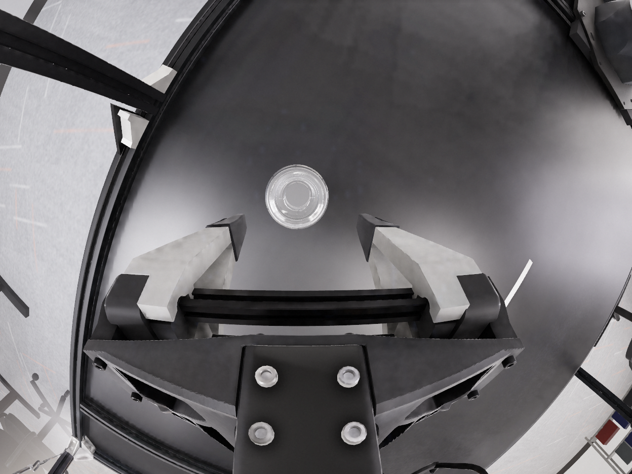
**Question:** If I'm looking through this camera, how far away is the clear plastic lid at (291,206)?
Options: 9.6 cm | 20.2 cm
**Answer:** 20.2 cm

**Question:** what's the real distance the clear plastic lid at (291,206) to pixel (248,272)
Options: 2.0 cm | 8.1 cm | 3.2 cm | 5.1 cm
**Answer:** 8.1 cm

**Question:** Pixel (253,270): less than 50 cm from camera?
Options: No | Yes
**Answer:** Yes

